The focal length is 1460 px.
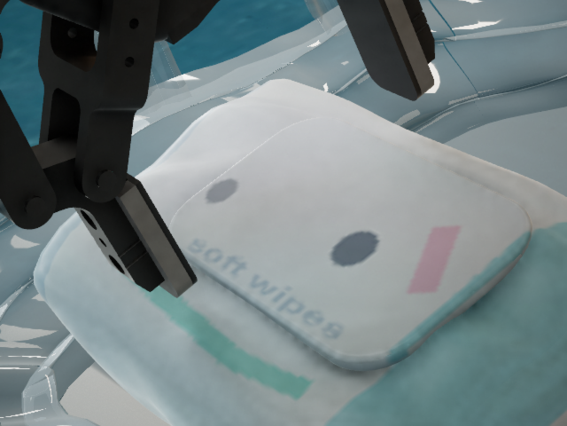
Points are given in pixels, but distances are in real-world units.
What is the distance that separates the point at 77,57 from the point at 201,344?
81 millimetres

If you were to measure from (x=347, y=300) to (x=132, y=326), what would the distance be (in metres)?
0.069

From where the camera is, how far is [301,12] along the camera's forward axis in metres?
0.694

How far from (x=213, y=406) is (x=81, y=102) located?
0.084 m

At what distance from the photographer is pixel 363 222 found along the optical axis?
1.271 feet

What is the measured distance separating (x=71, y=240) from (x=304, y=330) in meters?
0.106

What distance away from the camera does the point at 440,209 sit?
38.0cm

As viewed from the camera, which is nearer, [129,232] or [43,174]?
[43,174]

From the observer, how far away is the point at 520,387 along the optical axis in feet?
1.125

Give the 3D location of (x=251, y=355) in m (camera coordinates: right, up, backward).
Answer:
(-0.008, -0.036, -0.369)

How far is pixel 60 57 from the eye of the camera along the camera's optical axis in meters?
0.354

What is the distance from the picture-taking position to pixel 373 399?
342 millimetres

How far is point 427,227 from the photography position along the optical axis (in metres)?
0.376

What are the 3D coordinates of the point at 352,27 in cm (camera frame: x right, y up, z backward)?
(1.9, 5.1, -40.5)

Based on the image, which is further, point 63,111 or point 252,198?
point 252,198

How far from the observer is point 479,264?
0.358m

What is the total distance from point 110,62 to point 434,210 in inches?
3.83

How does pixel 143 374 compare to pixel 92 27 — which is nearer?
pixel 92 27

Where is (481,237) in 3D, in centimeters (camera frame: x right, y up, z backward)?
(5.0, -0.6, -36.6)

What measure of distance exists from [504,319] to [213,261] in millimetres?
87

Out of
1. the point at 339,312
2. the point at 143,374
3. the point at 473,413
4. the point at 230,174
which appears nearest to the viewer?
the point at 473,413

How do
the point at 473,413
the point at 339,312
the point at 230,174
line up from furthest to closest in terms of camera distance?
the point at 230,174, the point at 339,312, the point at 473,413

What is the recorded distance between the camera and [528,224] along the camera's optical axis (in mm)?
364
